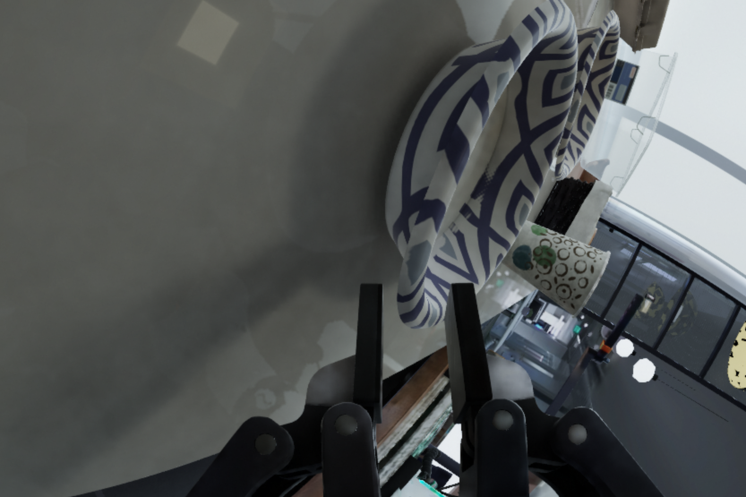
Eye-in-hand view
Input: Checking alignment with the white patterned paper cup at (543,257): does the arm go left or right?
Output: right
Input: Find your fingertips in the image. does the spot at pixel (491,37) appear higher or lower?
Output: higher
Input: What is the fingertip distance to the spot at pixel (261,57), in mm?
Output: 83 mm
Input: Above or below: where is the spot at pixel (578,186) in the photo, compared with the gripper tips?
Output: above
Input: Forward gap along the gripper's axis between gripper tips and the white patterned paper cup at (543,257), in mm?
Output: 183 mm
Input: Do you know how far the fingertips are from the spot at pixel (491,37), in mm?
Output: 121 mm
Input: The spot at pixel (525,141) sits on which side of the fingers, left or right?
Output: right
